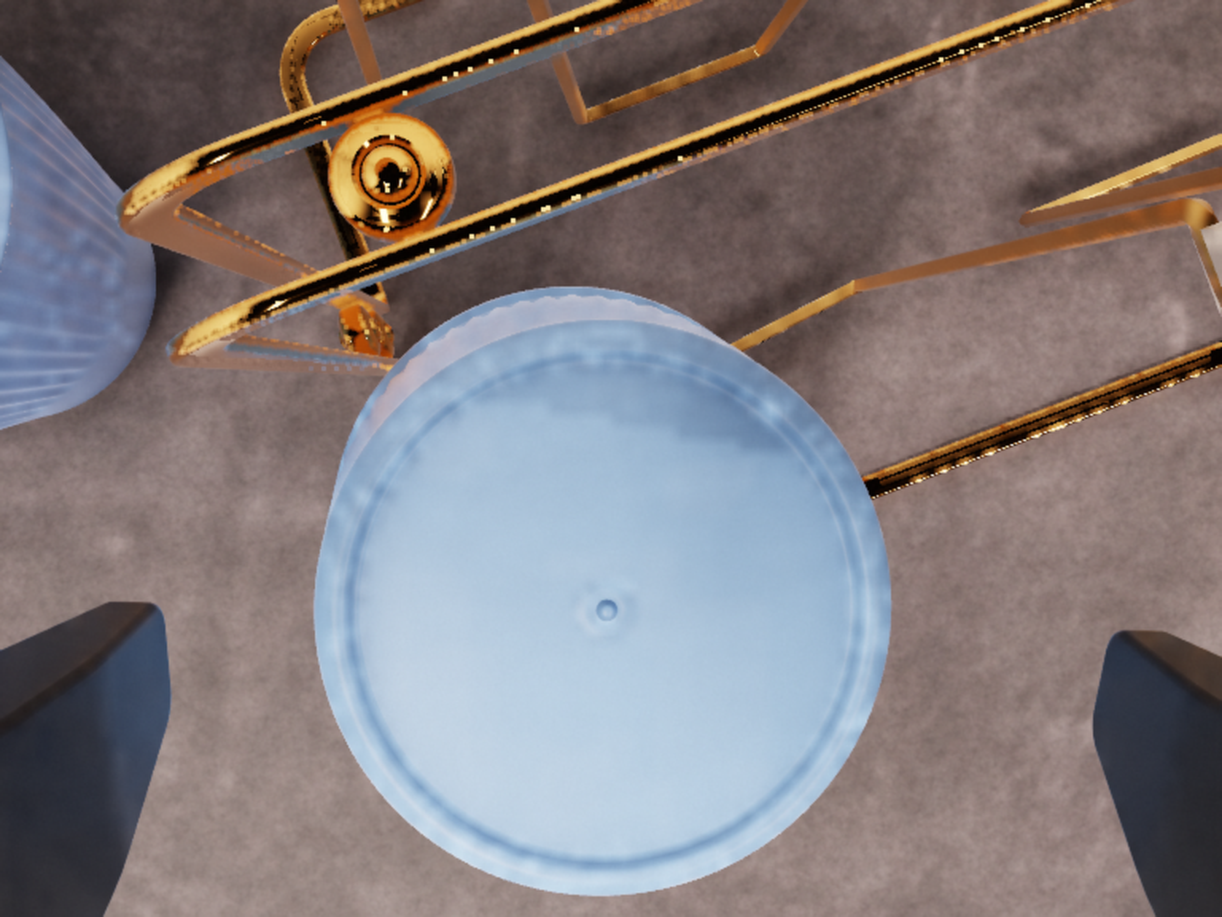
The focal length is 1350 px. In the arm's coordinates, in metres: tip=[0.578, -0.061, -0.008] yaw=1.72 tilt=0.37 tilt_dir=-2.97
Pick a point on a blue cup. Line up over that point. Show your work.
Blue cup: at (611, 500)
Going straight down, the gripper lands at: (627, 636)
Gap right in the picture ~ -0.002 m
Gap up in the picture ~ 0.013 m
Picture right, in the arm's axes = (cos(yaw), sin(yaw)) = (cos(1.72), sin(1.72)) = (-0.149, 0.989)
Picture up, in the arm's axes = (-sin(yaw), cos(yaw)) = (-0.989, -0.149)
Move = gap right * picture right + gap up * picture up = -0.002 * (-0.149, 0.989) + 0.013 * (-0.989, -0.149) = (-0.013, -0.004) m
Goal = tip + move = (0.578, -0.061) + (-0.013, -0.004) = (0.565, -0.065) m
Length of the move = sqrt((-0.013)**2 + (-0.004)**2) = 0.014 m
Lined up before moving (within 0.02 m)? 0.014 < 0.02, so yes
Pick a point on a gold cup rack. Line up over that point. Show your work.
Gold cup rack: at (404, 177)
Going straight down, the gripper lands at: (627, 636)
Gap right in the picture ~ -0.020 m
Gap up in the picture ~ 0.039 m
Picture right, in the arm's axes = (cos(yaw), sin(yaw)) = (cos(1.72), sin(1.72)) = (-0.149, 0.989)
Picture up, in the arm's axes = (-sin(yaw), cos(yaw)) = (-0.989, -0.149)
Move = gap right * picture right + gap up * picture up = -0.020 * (-0.149, 0.989) + 0.039 * (-0.989, -0.149) = (-0.036, -0.026) m
Goal = tip + move = (0.578, -0.061) + (-0.036, -0.026) = (0.542, -0.087) m
Length of the move = sqrt((-0.036)**2 + (-0.026)**2) = 0.044 m
Lined up before moving (within 0.02 m)? 0.044 >= 0.02, so no
